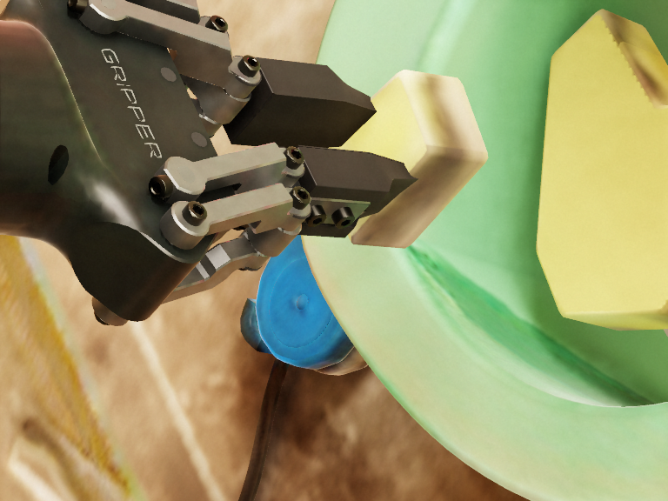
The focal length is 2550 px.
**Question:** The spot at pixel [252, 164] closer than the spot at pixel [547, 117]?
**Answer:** Yep.

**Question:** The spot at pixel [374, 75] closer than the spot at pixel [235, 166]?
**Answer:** Nope.

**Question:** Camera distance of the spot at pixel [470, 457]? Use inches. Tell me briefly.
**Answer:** It's about 27.8 inches away.

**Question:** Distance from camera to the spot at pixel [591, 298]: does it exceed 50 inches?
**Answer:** Nope.

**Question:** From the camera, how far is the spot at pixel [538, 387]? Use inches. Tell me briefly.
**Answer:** That's 27.6 inches.

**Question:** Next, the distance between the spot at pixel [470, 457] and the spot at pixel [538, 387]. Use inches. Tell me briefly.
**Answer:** That's roughly 1.1 inches.

